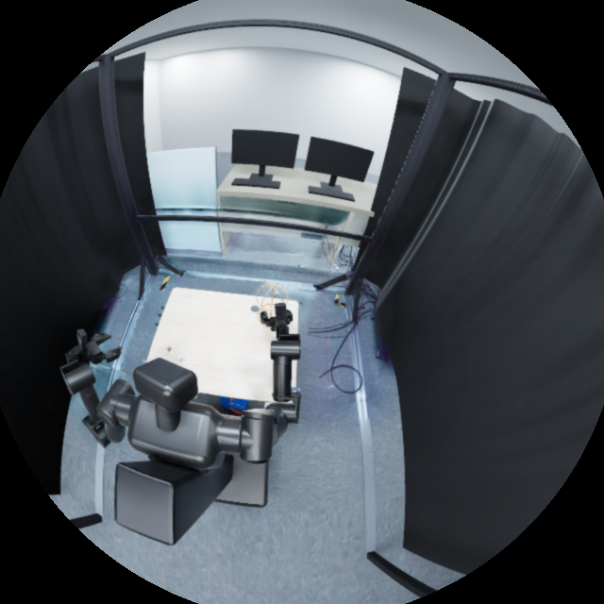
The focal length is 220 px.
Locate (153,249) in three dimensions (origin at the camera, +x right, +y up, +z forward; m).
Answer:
(-1.657, 0.584, 2.016)

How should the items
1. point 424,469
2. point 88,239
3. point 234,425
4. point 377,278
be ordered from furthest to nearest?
point 377,278 → point 88,239 → point 424,469 → point 234,425

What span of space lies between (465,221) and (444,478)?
1608mm

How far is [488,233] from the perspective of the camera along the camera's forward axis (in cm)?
85.8

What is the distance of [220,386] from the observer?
94.5 cm

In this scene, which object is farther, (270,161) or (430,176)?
(270,161)

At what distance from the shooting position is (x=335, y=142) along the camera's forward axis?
5.201 ft

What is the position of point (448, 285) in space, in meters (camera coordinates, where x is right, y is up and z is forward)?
(0.954, 0.107, 1.208)

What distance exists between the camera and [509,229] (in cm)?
71.4

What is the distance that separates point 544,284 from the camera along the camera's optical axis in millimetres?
541

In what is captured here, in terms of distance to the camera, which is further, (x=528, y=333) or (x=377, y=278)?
(x=377, y=278)

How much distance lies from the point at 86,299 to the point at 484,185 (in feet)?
10.258

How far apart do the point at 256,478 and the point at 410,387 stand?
1319 millimetres

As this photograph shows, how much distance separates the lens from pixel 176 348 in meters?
1.003

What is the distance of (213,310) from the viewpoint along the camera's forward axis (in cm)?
117.7

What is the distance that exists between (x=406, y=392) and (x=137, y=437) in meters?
1.810

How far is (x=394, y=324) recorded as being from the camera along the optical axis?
178.3 cm

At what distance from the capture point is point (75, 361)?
0.463m

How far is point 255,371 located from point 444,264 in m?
1.289

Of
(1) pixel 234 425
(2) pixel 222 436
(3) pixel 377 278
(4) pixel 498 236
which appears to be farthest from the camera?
(3) pixel 377 278

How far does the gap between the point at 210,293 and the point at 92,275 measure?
56.26 inches

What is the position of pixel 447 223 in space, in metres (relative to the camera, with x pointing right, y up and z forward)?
(0.930, 0.503, 1.126)

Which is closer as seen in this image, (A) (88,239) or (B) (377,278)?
(A) (88,239)
